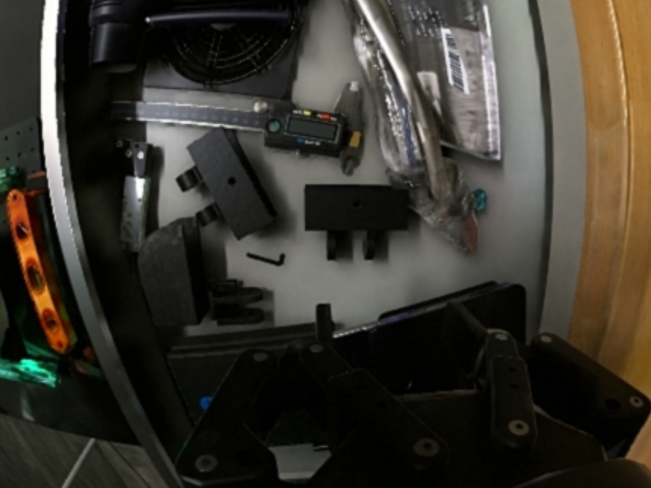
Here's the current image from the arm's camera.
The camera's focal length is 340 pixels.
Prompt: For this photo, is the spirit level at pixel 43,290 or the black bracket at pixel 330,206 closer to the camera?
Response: From the camera's viewpoint, the closer of the spirit level at pixel 43,290 and the black bracket at pixel 330,206 is the black bracket.

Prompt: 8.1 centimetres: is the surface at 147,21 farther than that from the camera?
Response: yep

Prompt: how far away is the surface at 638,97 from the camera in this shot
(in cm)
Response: The camera sees the surface at 638,97 at a depth of 11.7 centimetres.

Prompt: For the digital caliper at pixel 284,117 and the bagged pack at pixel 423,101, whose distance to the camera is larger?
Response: When the digital caliper at pixel 284,117 and the bagged pack at pixel 423,101 are compared by camera distance, the farther is the digital caliper.

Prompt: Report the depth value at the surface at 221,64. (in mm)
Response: Measured from the camera, the surface at 221,64 is 240 millimetres away.

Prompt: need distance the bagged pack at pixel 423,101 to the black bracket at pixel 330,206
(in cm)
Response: As the crow flies, the bagged pack at pixel 423,101 to the black bracket at pixel 330,206 is 9.8 centimetres.

